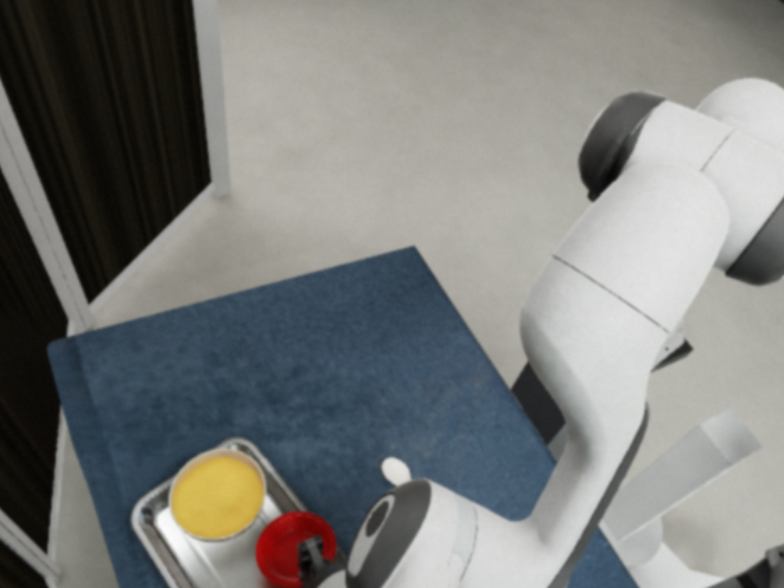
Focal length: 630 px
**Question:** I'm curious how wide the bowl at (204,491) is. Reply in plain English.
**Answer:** Looks like 0.116m.

